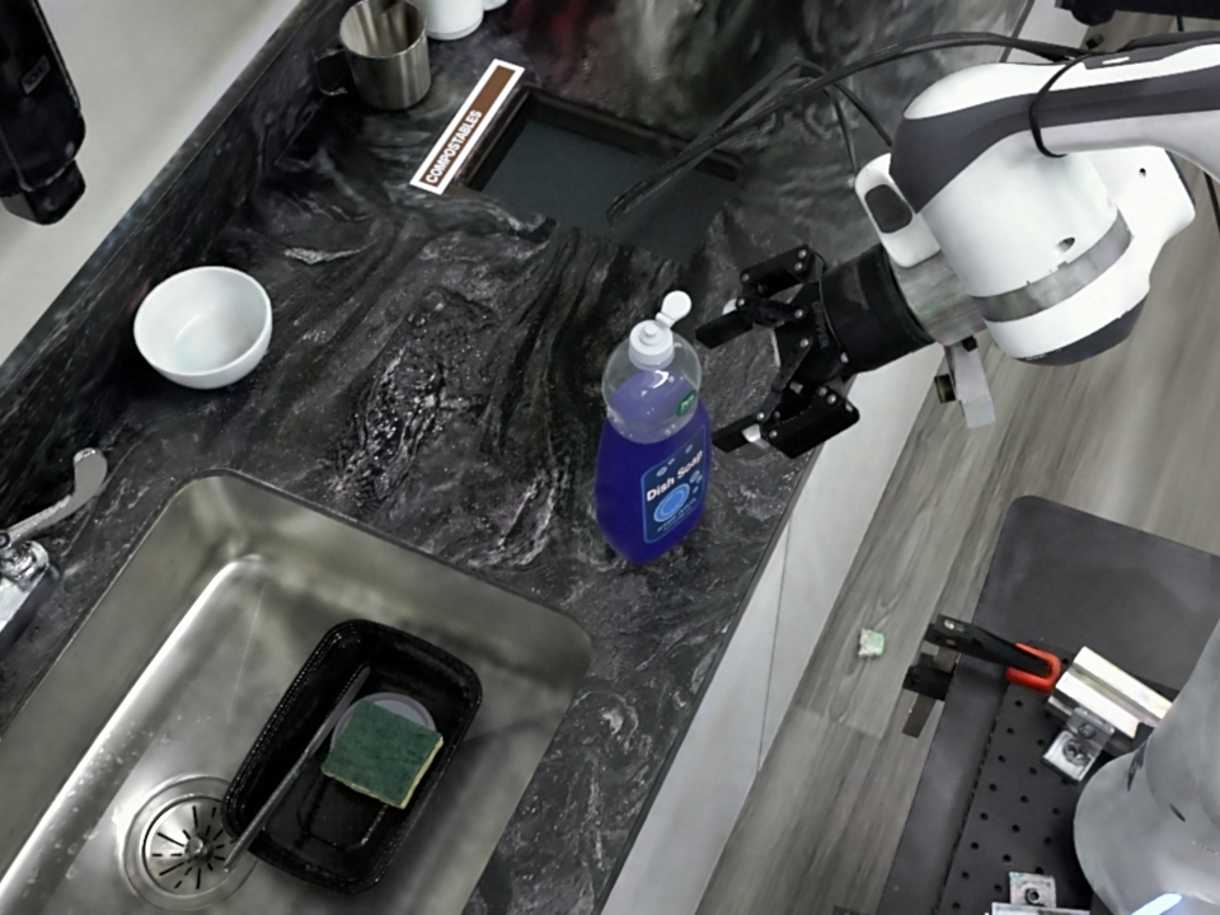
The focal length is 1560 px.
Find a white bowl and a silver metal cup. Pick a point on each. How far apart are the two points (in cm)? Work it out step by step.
White bowl: at (231, 325), depth: about 140.2 cm
Silver metal cup: at (388, 61), depth: about 148.4 cm
Gap in the image plane: about 28.8 cm
Depth gap = 148.4 - 140.2 = 8.2 cm
Total distance = sqrt(gap in the image plane^2 + depth gap^2) = sqrt(28.8^2 + 8.2^2) = 29.9 cm
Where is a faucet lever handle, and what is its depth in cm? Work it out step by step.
Pixel: (87, 465)
Opposite edges: (0, 556), (104, 456)
Size in the image = sqrt((104 - 0)^2 + (556 - 456)^2) = 144 px
Real size: about 11.3 cm
Depth = focal length * real size / size in the image = 1560 * 11.3 / 144 = 122.4 cm
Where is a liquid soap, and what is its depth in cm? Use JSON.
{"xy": [639, 420], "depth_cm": 109.3}
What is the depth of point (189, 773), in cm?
134.3
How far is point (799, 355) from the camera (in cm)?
105.5
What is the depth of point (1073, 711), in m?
1.229
